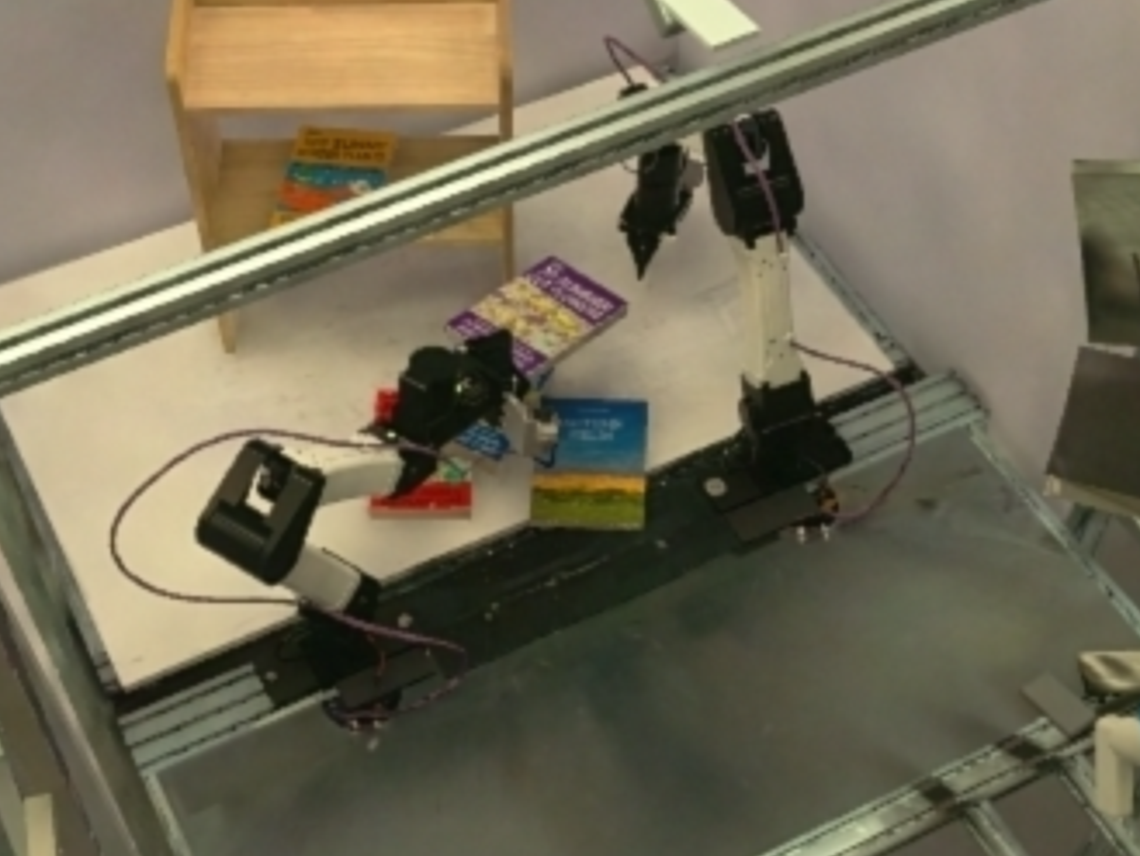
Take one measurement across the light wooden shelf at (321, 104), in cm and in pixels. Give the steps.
Physical span ≈ 39.7 cm
Opposite edges: (173, 107), (512, 101)
Span in pixels = √((512 − 173)² + (107 − 101)²) = 339 px
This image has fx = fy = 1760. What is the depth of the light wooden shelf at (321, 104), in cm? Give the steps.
Distance from the camera = focal length × physical span ÷ span in pixels = 1760 × 39.7 ÷ 339 = 206.1 cm
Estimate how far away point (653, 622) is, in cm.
215.7
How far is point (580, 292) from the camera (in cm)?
219.7
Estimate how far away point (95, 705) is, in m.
1.48
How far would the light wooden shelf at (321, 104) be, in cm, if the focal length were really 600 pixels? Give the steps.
Distance from the camera = focal length × physical span ÷ span in pixels = 600 × 39.7 ÷ 339 = 70.3 cm
